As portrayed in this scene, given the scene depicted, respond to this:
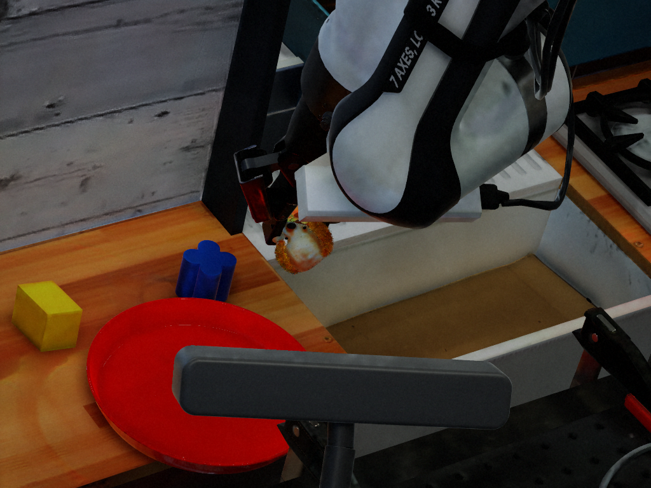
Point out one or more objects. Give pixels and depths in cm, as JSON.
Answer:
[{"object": "yellow block", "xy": [50, 309], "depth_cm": 181.1}, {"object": "blue block", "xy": [206, 272], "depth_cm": 188.3}]

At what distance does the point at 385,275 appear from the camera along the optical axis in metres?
2.087

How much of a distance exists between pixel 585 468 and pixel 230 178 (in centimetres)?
46.4

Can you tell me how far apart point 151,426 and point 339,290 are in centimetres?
32.0

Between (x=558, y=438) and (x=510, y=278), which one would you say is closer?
(x=558, y=438)

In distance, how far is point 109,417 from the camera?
1.761m

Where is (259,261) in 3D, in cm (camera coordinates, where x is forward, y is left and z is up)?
(196.8, 5.5, -1.4)

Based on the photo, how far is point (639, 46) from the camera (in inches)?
88.19

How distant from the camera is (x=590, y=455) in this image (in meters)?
1.651

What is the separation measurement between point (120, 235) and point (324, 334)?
0.189m

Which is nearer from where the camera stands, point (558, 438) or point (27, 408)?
point (558, 438)

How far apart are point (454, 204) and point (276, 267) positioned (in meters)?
0.442

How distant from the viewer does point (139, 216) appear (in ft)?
6.496

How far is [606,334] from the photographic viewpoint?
1706mm

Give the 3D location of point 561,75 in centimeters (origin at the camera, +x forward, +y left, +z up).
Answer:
(159.8, -15.7, 11.2)

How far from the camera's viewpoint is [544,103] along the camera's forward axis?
62.54 inches

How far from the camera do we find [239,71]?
6.296 ft
